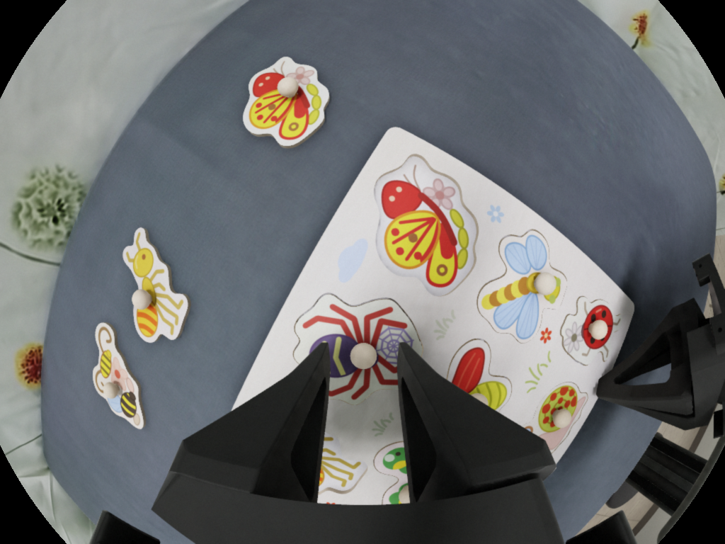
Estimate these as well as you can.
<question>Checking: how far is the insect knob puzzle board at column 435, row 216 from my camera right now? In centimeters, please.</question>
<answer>I'd estimate 14.0cm.</answer>
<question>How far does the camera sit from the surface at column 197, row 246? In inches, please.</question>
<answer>Around 5.6in.</answer>
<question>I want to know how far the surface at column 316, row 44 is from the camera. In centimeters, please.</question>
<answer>The surface at column 316, row 44 sits about 14.6cm away.</answer>
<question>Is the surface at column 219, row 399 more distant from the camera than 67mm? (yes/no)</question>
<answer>yes</answer>
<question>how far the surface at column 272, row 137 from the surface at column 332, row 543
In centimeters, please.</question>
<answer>My estimate is 17.5cm.</answer>
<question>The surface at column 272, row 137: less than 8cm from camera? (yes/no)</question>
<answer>no</answer>
